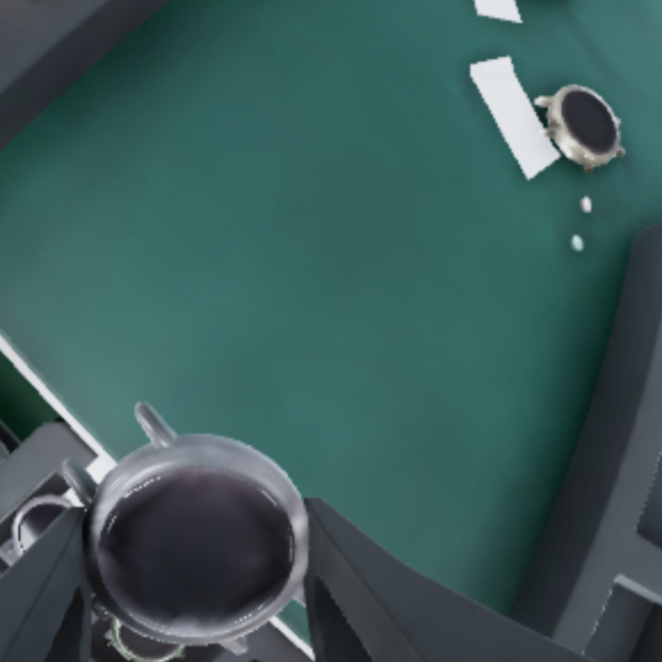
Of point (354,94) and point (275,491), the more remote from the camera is point (354,94).
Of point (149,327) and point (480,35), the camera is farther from point (480,35).
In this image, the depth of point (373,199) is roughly 26.2 cm.
